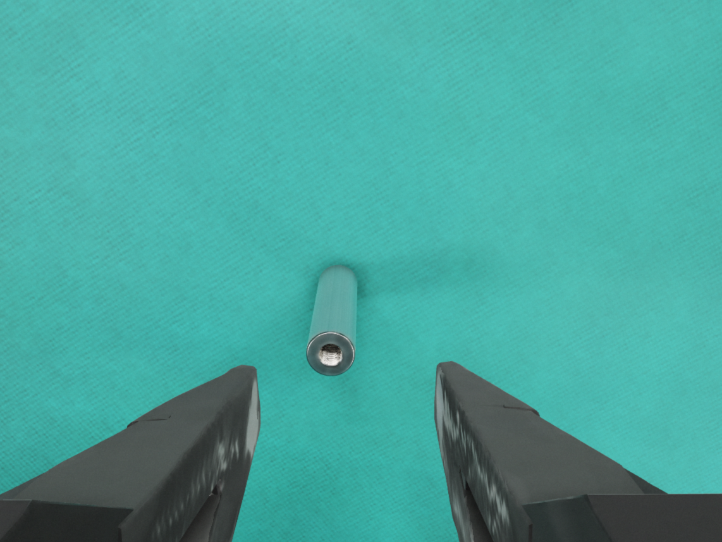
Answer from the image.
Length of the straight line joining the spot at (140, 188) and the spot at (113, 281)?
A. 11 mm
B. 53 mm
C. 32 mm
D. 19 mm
C

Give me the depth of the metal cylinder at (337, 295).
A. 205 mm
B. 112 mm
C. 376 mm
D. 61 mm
A

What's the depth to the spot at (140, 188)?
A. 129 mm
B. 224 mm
B

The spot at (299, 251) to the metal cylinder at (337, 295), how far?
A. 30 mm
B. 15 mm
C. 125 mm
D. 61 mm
A

